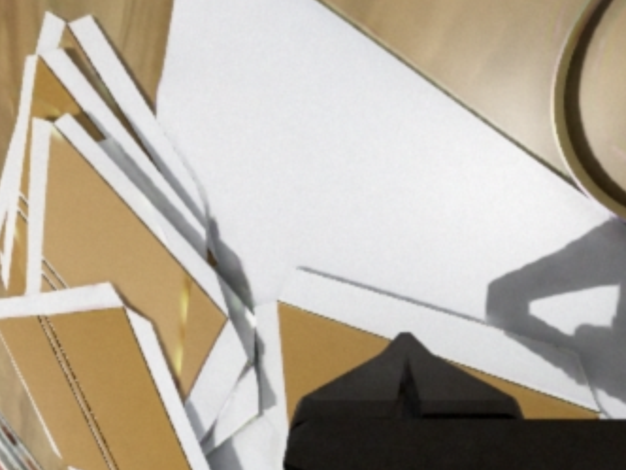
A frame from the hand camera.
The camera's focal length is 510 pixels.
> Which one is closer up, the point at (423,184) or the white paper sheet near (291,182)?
The point at (423,184), I think.
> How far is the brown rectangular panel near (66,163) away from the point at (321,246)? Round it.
About 18 cm.
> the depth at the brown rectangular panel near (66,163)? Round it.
About 33 cm from the camera.
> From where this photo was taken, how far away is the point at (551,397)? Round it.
The point at (551,397) sits about 17 cm away.
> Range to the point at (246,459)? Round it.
Around 34 cm.
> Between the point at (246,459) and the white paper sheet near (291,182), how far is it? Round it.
approx 20 cm
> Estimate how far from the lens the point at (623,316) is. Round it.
That's 15 cm.
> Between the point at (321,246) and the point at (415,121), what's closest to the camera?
Should be the point at (415,121).
